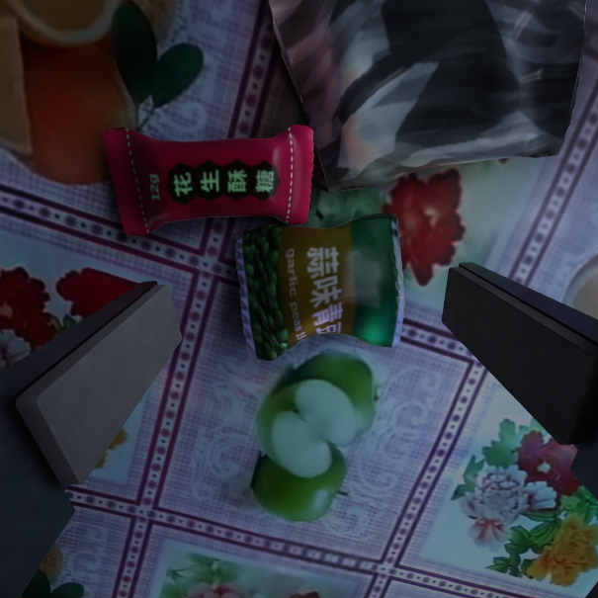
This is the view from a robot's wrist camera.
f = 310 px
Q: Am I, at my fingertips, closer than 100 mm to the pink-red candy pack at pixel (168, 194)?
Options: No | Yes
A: Yes
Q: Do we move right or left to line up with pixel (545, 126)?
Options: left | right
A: right
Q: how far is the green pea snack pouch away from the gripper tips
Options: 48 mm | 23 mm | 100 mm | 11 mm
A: 23 mm
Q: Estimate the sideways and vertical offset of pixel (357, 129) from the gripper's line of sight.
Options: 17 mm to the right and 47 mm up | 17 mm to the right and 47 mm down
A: 17 mm to the right and 47 mm up
